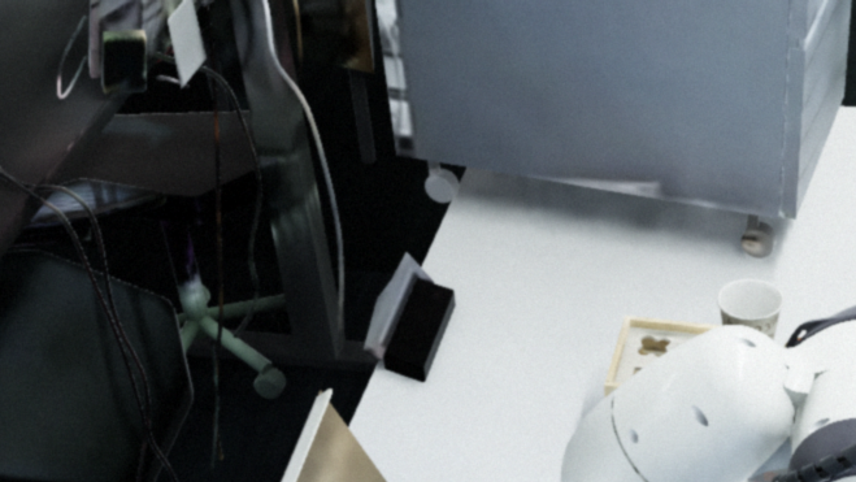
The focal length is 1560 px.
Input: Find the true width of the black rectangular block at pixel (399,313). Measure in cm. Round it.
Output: 11cm.
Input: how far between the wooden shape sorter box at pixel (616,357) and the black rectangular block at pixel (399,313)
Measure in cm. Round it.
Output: 41cm.
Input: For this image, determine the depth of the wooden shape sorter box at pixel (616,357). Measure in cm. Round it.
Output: 194cm.
